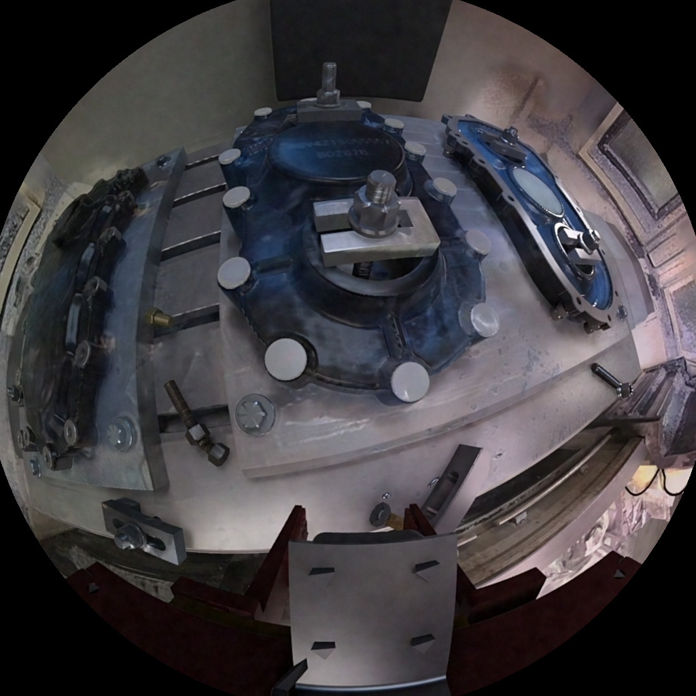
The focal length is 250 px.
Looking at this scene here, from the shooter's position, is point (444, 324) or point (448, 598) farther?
point (444, 324)

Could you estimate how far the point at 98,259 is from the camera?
16.6 cm

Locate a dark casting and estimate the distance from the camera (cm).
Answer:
(72, 288), 14.4 cm

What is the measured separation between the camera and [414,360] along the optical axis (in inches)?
5.90

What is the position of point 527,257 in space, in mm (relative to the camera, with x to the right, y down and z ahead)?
(212, -107, 231)

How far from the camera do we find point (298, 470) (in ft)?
0.578

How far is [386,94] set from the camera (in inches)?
21.49

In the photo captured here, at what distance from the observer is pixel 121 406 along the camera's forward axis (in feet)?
0.534

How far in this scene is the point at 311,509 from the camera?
186 mm

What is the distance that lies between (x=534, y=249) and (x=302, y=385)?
0.270 metres

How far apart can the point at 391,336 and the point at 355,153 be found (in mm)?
157

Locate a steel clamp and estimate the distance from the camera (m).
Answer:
(344, 251), 0.134 m

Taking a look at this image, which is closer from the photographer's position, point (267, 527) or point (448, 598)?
point (448, 598)

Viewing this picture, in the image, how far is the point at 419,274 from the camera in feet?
0.491

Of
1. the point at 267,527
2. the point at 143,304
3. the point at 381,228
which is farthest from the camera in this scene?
the point at 143,304

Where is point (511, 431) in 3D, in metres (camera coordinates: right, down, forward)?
(0.172, 0.088, 0.216)

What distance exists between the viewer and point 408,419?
0.187m

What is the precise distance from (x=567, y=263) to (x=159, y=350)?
46.9cm

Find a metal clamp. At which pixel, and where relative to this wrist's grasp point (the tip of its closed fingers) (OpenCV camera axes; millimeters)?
(446,506), offset (73, 30, 48)

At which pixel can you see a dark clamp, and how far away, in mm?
(128,514), 132 mm

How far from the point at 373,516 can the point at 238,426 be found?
12.8cm
